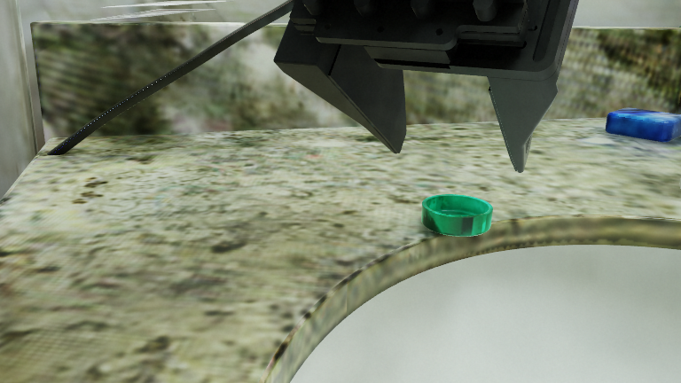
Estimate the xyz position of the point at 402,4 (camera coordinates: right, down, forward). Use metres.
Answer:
(0.020, -0.059, 0.203)

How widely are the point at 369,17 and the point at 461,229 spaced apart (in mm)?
120

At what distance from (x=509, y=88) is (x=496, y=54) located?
0.012m

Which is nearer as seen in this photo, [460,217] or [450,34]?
[450,34]

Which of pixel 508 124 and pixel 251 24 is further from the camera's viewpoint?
pixel 251 24

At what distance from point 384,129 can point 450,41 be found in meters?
0.091

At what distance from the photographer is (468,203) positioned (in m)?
0.317

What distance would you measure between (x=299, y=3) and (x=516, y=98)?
0.266 feet

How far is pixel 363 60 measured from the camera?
0.257m

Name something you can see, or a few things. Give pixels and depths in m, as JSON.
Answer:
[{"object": "black power cord", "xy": [183, 70], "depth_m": 0.414}, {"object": "blue box", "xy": [647, 125], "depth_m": 0.485}]

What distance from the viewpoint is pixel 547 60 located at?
0.187 metres

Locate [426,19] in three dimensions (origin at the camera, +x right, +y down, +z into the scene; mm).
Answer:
(27, -53, 197)

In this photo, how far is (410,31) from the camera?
19.7cm

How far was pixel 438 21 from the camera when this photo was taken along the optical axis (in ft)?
0.638

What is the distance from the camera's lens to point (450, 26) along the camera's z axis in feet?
0.630

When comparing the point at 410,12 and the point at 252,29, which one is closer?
the point at 410,12

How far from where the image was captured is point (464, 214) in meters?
0.314

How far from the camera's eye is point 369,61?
0.853ft
